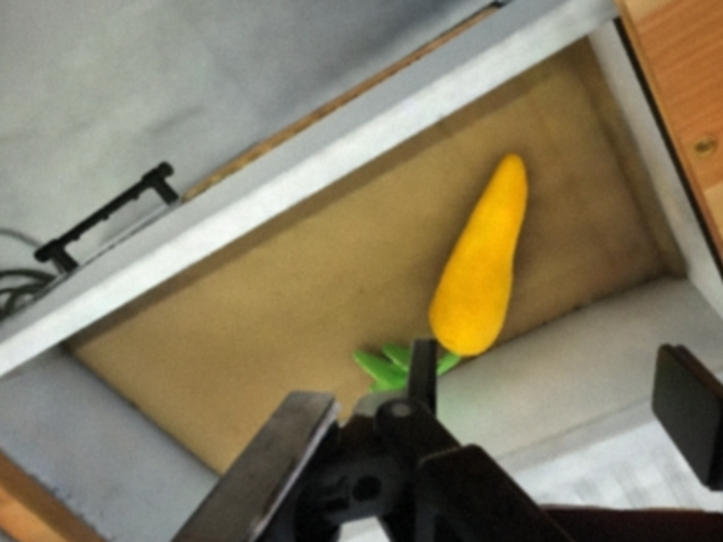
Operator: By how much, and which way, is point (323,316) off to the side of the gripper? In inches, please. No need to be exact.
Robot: 4 inches left
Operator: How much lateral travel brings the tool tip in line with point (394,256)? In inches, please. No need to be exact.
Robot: 2 inches left
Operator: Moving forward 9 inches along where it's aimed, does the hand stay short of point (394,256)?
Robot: No
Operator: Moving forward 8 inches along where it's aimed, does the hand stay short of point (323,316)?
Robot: No
